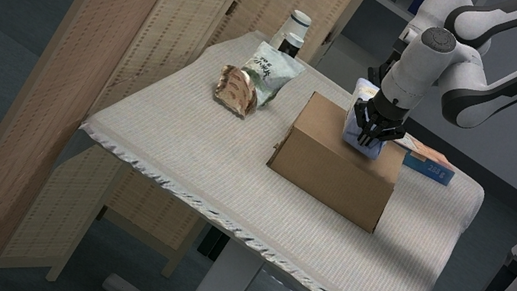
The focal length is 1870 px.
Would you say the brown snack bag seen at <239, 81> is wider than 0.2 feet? Yep
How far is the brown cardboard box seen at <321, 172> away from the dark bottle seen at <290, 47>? 1.5 feet
